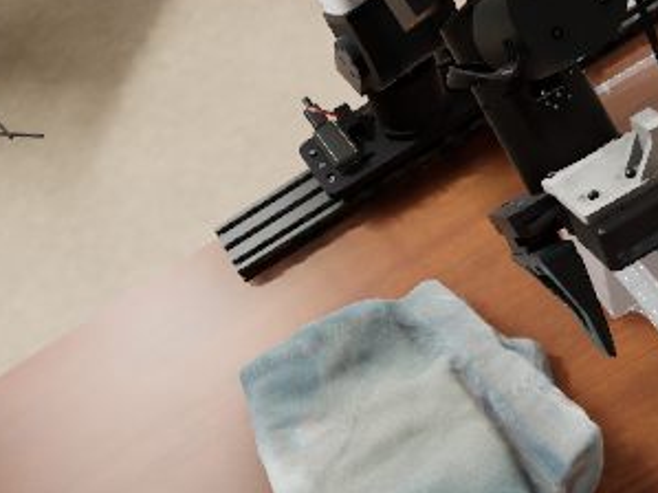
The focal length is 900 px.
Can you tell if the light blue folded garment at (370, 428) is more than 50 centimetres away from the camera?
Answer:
yes
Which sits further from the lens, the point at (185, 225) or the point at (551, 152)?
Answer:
point at (185, 225)
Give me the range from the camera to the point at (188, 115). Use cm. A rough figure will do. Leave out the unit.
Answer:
207
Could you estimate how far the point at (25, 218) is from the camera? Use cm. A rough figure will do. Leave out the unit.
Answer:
206
